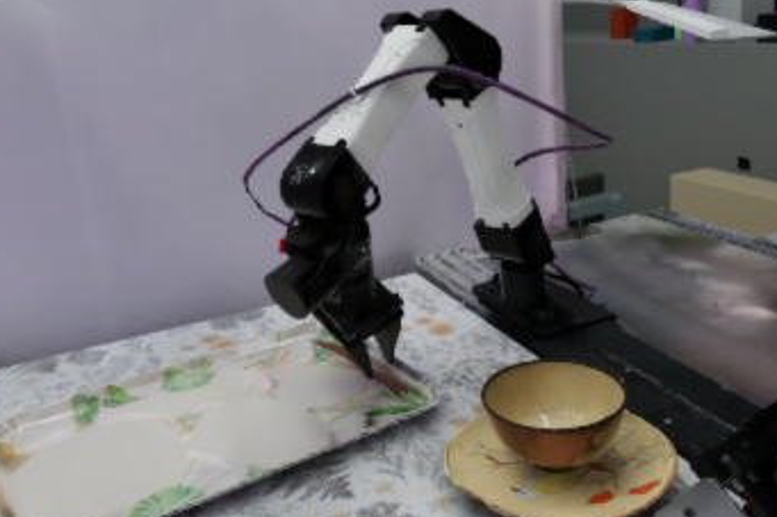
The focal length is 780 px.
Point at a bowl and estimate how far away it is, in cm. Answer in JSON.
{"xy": [532, 408], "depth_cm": 77.0}
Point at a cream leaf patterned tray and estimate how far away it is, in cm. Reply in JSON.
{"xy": [224, 429], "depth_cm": 85.5}
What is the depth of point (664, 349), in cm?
95.6
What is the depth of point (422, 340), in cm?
103.8
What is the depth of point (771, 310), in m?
1.027
